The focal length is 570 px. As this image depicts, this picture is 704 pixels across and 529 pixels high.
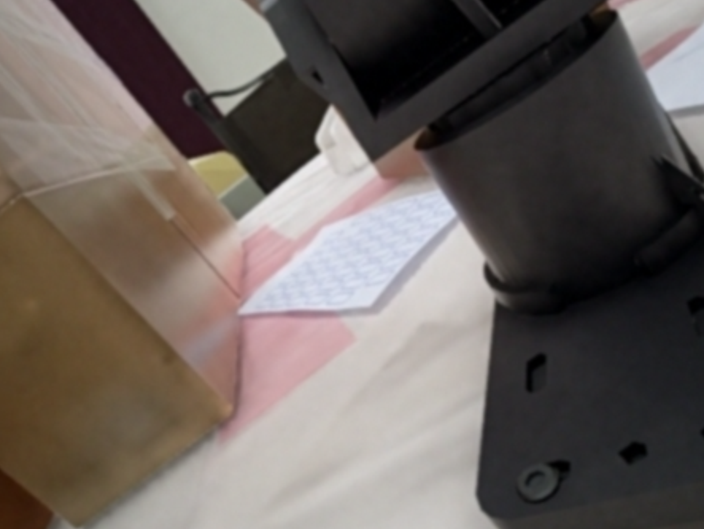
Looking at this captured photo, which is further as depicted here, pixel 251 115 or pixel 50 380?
pixel 251 115

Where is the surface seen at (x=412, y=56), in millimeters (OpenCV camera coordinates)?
(17, -58, 170)

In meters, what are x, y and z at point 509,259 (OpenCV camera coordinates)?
(0.046, -0.001, 0.168)

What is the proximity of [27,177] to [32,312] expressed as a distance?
0.064m

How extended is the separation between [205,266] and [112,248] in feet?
0.537

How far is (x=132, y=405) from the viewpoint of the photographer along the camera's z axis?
0.918 feet

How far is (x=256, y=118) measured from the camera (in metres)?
1.347

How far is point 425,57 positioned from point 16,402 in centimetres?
24.4

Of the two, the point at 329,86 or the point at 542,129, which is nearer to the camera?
the point at 542,129

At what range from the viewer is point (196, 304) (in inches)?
14.48

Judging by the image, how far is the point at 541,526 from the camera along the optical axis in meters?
0.112

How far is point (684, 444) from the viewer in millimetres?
105

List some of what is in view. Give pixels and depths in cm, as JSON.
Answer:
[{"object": "white label sheet", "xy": [342, 264], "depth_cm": 37.9}]

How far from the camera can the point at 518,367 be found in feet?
0.508

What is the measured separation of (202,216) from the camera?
0.610 metres

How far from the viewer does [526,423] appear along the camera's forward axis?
135mm

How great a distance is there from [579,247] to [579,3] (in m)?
0.058

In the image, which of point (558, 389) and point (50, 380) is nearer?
point (558, 389)
